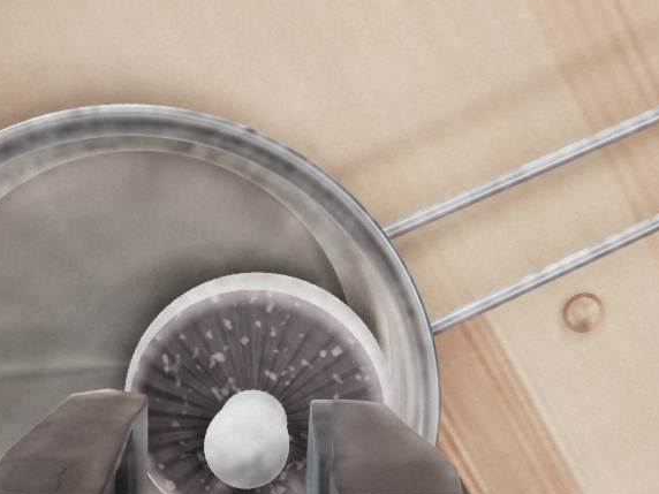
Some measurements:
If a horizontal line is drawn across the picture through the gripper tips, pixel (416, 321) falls above it.
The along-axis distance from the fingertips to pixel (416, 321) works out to 20 mm.
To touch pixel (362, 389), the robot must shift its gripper 23 mm right, 4 mm up and 24 mm forward.
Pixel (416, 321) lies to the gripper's right.
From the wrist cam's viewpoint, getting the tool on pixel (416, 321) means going up.
